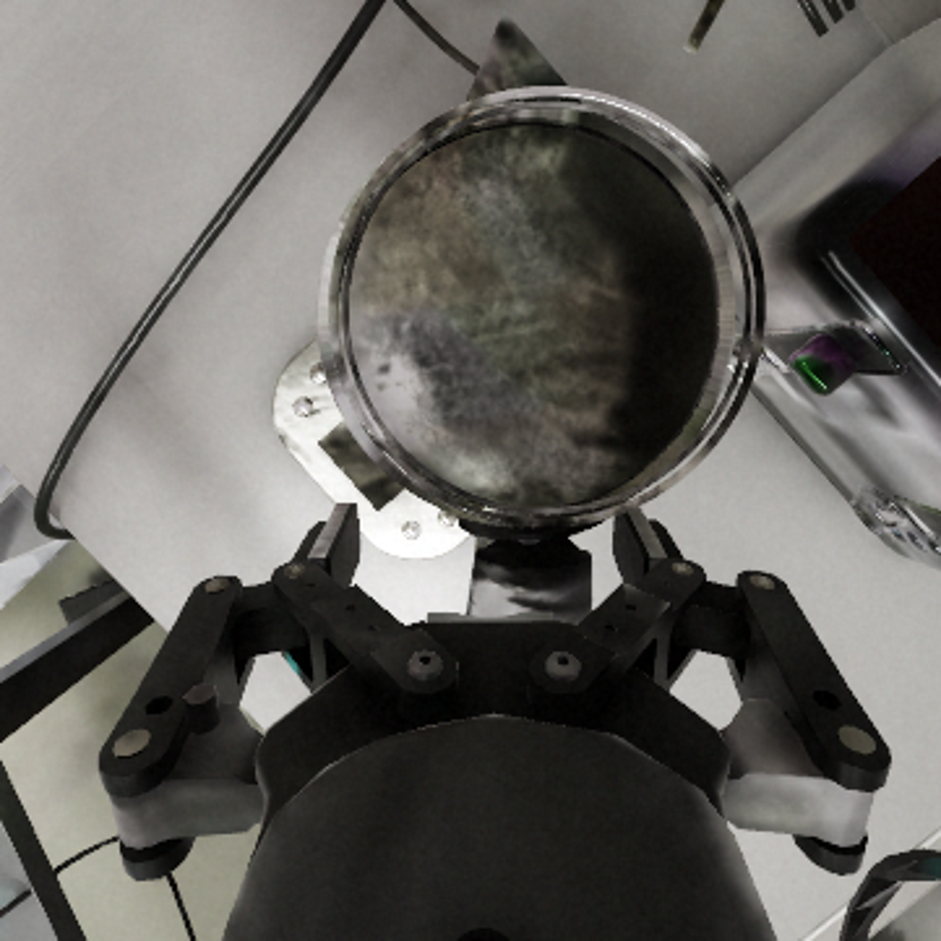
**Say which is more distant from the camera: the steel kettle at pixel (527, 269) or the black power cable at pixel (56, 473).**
black power cable

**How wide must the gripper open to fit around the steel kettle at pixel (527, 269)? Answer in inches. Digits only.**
4.5

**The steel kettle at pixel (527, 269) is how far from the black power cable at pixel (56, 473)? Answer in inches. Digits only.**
14.6

